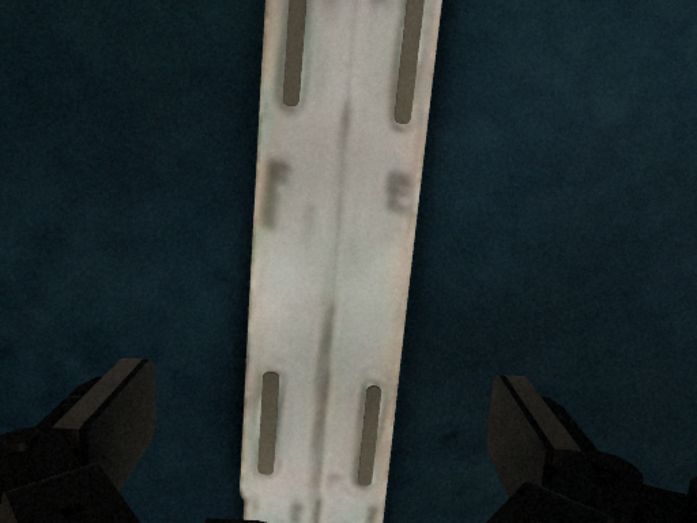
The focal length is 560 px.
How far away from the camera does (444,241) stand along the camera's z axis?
224mm

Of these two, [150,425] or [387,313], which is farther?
[387,313]

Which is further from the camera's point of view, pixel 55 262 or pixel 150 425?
pixel 55 262

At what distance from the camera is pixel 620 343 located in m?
0.234

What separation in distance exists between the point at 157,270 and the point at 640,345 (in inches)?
7.88

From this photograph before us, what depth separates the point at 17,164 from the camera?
21.6cm

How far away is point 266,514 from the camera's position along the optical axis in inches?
9.12

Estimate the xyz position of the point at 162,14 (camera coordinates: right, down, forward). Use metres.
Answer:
(-0.067, -0.090, 0.205)

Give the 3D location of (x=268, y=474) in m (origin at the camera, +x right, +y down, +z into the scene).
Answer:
(-0.032, 0.086, 0.227)

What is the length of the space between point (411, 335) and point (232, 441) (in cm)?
9.0

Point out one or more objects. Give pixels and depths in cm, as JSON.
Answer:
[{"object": "long white slab", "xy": [323, 338], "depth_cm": 21.5}]

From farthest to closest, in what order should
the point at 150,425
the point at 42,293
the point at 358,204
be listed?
the point at 42,293
the point at 358,204
the point at 150,425

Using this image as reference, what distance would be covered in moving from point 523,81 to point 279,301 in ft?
0.404

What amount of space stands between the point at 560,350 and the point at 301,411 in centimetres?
10.9

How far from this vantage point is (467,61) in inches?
8.24

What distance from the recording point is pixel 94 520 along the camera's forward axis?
0.071m

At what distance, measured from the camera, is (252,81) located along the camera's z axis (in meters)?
0.210

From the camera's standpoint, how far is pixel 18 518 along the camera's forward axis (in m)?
0.071
